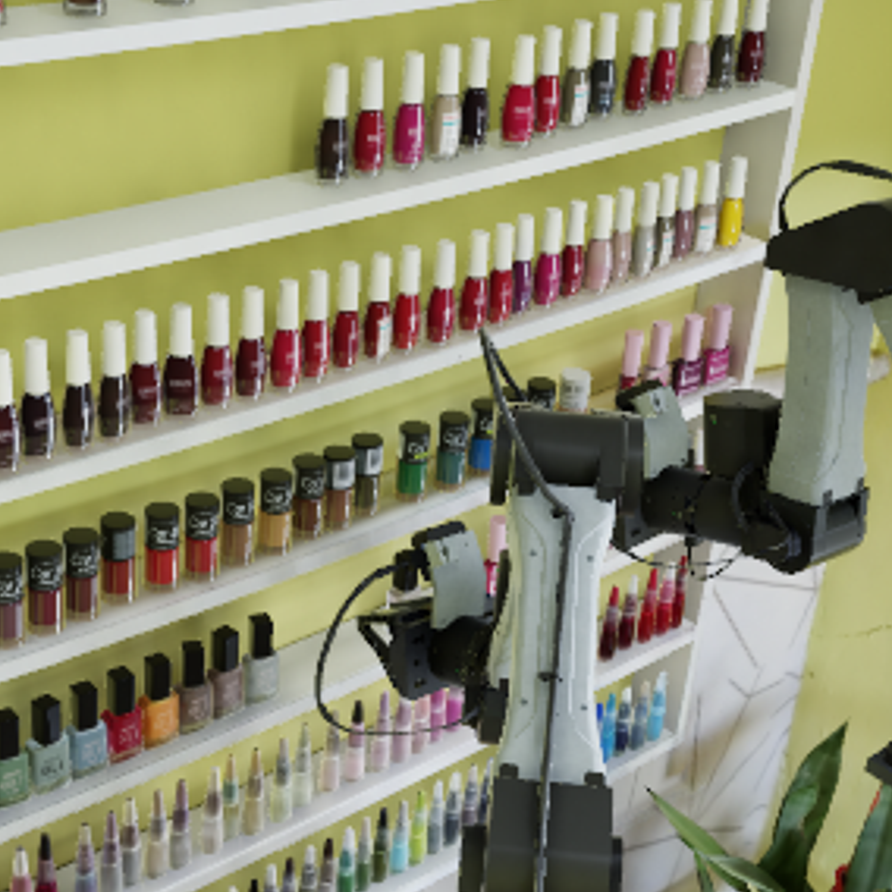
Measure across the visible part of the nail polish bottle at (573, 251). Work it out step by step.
Actual size ≈ 8.5 cm
Edge pixels: (570, 301), (577, 201)
Size in the image = sqrt((577 - 570)^2 + (301 - 201)^2) = 100 px
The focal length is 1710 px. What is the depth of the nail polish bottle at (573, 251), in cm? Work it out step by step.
Depth = focal length * actual size / size in the image = 1710 * 8.5 / 100 = 145.3 cm
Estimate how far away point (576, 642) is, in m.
0.983
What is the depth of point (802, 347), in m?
1.293
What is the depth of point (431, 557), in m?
1.335
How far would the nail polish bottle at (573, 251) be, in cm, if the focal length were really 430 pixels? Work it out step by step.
Depth = focal length * actual size / size in the image = 430 * 8.5 / 100 = 36.5 cm
